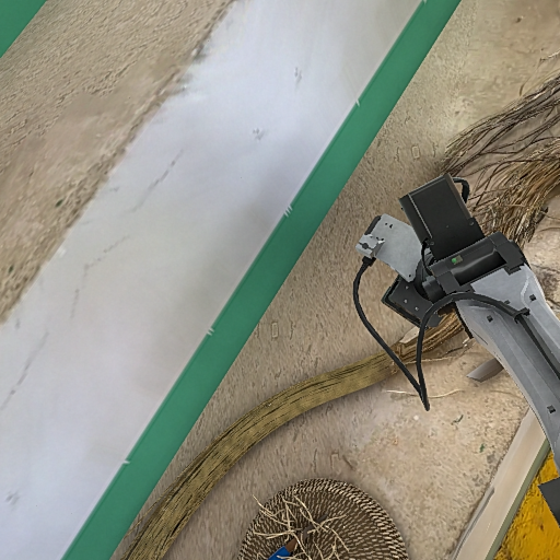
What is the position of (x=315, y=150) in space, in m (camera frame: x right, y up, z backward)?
(0.057, 0.209, -0.889)

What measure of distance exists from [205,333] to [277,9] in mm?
467

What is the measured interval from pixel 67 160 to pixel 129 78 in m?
0.131

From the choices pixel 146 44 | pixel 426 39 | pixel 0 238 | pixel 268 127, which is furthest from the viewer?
pixel 426 39

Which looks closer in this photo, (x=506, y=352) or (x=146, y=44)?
(x=506, y=352)

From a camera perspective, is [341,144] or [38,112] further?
[341,144]

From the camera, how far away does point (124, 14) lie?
0.775 meters

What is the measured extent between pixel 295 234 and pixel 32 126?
1.402ft

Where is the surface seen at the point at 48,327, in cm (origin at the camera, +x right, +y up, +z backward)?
(-26.7, -5.5, -63.6)

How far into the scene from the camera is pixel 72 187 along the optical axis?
2.113 ft

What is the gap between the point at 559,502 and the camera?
11.50 inches

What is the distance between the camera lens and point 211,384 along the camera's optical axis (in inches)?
35.51

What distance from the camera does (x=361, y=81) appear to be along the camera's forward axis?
3.005 ft

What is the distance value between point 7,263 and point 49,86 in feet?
0.953

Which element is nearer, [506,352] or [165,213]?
[506,352]

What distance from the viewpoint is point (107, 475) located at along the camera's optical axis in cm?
79.5

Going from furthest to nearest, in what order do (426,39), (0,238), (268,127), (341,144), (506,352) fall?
(426,39) → (341,144) → (268,127) → (0,238) → (506,352)

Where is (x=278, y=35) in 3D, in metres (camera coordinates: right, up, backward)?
(-0.002, 0.330, -0.742)

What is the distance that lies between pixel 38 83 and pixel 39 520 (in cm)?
60.7

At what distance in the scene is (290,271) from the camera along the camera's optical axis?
3.136 feet

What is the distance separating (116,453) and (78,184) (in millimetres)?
391

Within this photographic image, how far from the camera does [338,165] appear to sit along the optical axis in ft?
3.122

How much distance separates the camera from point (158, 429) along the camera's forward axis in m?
0.842
